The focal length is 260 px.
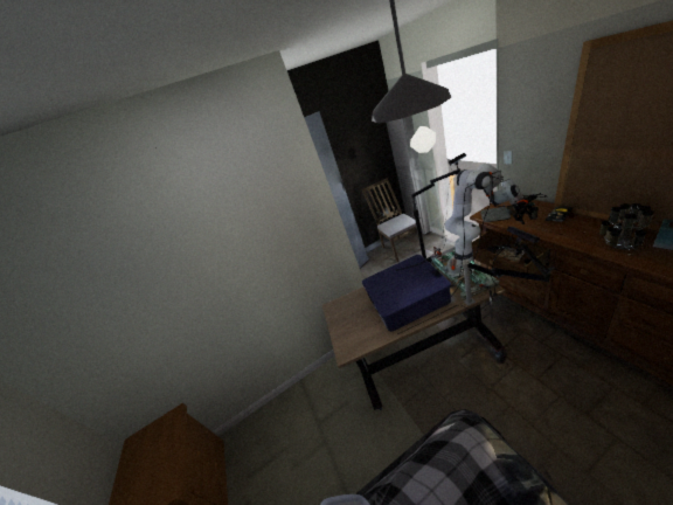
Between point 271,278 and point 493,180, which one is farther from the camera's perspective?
point 271,278

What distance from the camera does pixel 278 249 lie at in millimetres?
2001

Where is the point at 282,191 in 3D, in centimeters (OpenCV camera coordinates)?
(-38.0, -42.5, 185.3)

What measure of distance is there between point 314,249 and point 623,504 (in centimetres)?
230.0

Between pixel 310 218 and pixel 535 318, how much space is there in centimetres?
215.6

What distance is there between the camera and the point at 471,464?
111.9 cm

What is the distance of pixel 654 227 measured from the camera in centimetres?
150.5

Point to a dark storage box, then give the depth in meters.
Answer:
(417, 292), 1.687 meters

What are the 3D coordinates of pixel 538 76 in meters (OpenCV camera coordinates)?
(1.420, -1.241, 1.772)

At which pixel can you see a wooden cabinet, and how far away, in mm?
[563, 297], 1920 mm

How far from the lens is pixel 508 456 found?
115.9 centimetres

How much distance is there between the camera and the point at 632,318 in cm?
154.9

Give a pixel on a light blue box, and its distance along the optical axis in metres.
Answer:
(667, 233), 1.353 metres

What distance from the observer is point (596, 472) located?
4.579 feet

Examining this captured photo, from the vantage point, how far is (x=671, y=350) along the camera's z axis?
57.05 inches

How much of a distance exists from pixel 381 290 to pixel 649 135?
178.2 cm

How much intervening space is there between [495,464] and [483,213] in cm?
182.8

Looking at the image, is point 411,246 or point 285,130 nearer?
point 285,130

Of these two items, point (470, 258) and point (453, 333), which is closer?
point (470, 258)

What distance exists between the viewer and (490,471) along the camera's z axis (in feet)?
3.563
